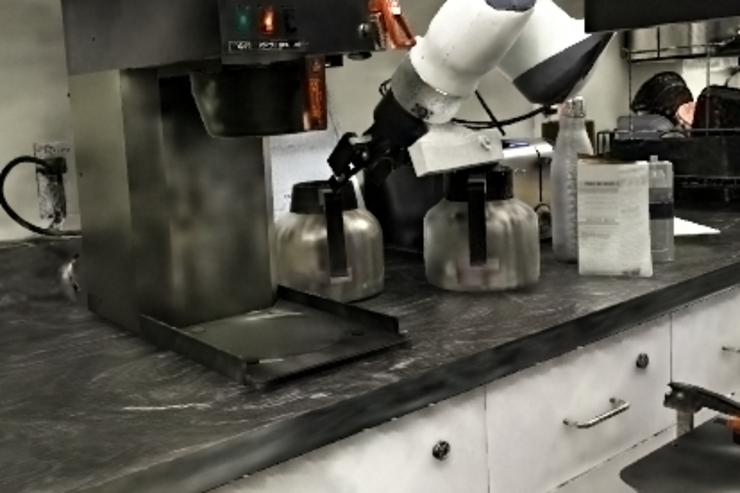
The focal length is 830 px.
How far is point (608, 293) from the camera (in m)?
1.110
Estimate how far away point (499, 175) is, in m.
1.165
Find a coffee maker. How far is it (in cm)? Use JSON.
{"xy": [265, 34], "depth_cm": 82.8}
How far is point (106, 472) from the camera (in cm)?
66.7
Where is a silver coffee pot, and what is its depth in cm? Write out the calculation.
Position in the image: (460, 254)
Edge pixels: (481, 173), (481, 292)
Size in the image = 292 - 173 = 119 px
Physical size ≈ 16.7 cm
Distance = focal length × physical size / size in the image = 830 × 16.7 / 119 = 116.5 cm
